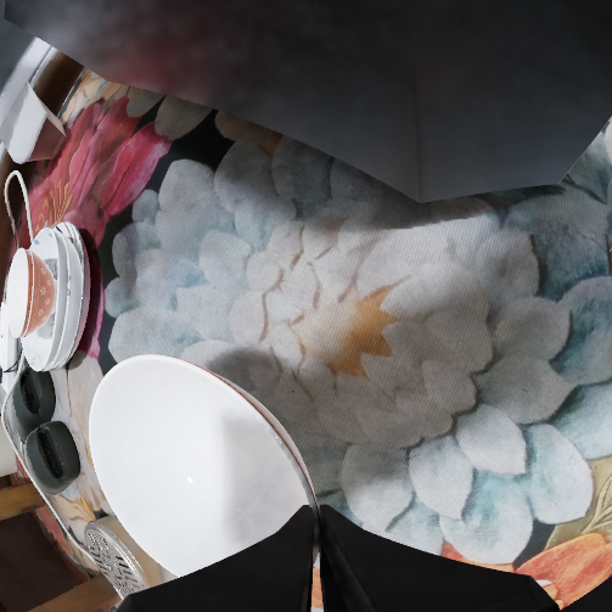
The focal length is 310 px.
How much further from the lens than the spot at x=588, y=269 is the bowl @ x=41, y=273 in centimeters? Use a full sentence. Answer: The depth gap between the spot at x=588, y=269 and the farther bowl @ x=41, y=273 is 11.8 cm.
How much further from the lens than the spot at x=469, y=147 is the spot at x=554, y=438 in centimeters? Use a full sentence. Answer: The depth gap between the spot at x=469, y=147 and the farther spot at x=554, y=438 is 4.9 cm.
How much further from the lens than the spot at x=533, y=399 is the black slipper @ x=48, y=448 in centimeters? Use a full sentence. Answer: The depth gap between the spot at x=533, y=399 and the farther black slipper @ x=48, y=448 is 15.6 cm.
How much further from the lens than the spot at x=428, y=83 is the spot at x=375, y=108 in centimeters? Use a full sentence. Answer: The depth gap between the spot at x=428, y=83 and the farther spot at x=375, y=108 is 2.6 cm.
Report the depth value at the spot at x=231, y=347. (in centimeters) Use a full sentence. Answer: The spot at x=231, y=347 appears at a camera distance of 23.5 cm.
Can you estimate how far the bowl @ x=41, y=273 is from the black slipper @ x=48, y=448 in centimeters? Use a full sentence. Answer: The black slipper @ x=48, y=448 and the bowl @ x=41, y=273 sit about 27.0 cm from each other.
